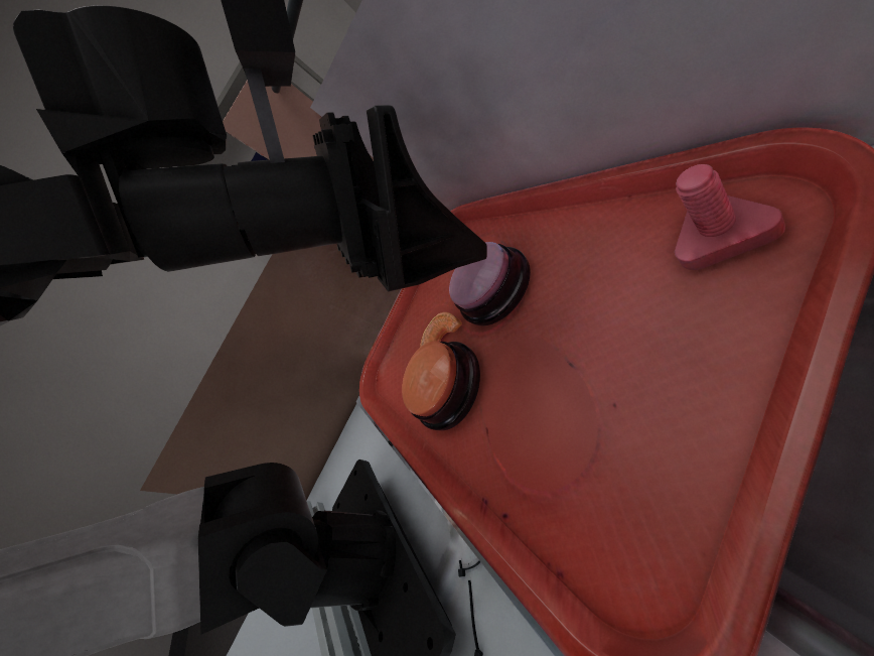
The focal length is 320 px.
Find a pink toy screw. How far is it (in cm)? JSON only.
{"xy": [720, 216], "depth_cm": 17.5}
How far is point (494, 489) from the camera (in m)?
0.236
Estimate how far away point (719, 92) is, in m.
0.181
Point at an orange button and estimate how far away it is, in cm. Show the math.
Position in the image: (431, 373)
Opposite edges: (421, 422), (461, 342)
Size in the image = sqrt((461 - 421)**2 + (422 - 342)**2) = 89 px
Physical size ~ 8.3 cm
Depth = focal length * physical size / size in the image = 320 * 8.3 / 89 = 29.8 cm
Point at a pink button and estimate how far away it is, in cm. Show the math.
Position in the image: (496, 284)
Opposite edges: (460, 311), (523, 254)
Size in the image = sqrt((523 - 460)**2 + (311 - 254)**2) = 85 px
Physical size ~ 8.2 cm
Depth = focal length * physical size / size in the image = 320 * 8.2 / 85 = 30.9 cm
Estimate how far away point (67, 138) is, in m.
0.149
